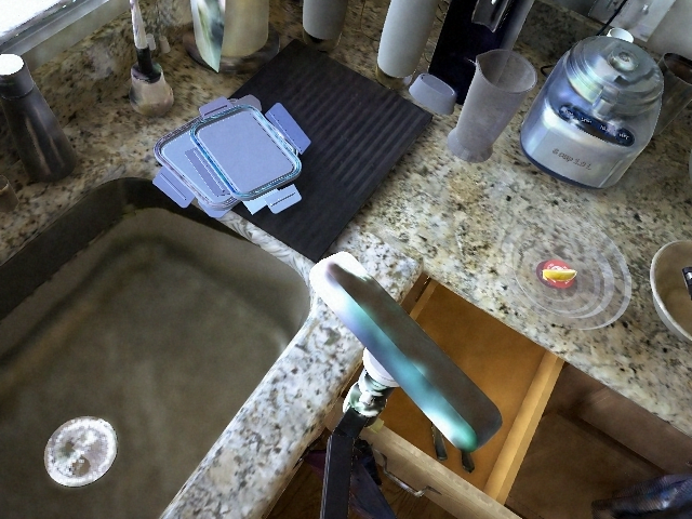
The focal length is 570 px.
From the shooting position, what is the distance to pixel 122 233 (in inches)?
41.39

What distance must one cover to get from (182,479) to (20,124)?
23.13 inches

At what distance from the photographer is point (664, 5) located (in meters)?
1.070

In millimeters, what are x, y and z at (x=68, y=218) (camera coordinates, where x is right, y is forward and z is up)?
(-444, 912, 65)

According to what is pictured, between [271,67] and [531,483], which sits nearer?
[271,67]

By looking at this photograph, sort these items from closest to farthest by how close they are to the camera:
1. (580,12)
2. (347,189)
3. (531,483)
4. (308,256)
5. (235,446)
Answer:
1. (235,446)
2. (308,256)
3. (347,189)
4. (580,12)
5. (531,483)

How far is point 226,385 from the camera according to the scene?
100.9 centimetres

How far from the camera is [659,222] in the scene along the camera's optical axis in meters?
1.045

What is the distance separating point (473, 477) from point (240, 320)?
49.2 cm

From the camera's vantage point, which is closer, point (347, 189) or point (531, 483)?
point (347, 189)

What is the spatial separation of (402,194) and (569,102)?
1.073ft

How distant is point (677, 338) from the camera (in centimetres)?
92.1

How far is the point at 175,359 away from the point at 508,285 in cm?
59.3

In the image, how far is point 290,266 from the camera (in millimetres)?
910

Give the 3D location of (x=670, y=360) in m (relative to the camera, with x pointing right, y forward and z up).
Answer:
(0.512, 0.898, -0.159)

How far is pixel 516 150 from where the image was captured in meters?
1.083

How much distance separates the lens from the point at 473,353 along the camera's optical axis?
1.037 metres

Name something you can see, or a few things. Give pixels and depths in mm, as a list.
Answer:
- small plastic container (423,89): 1087 mm
- clear plastic lid (575,244): 966 mm
- dark gray bottle (26,119): 788 mm
- off-white bottle (415,25): 984 mm
- light blue container lid (224,155): 936 mm
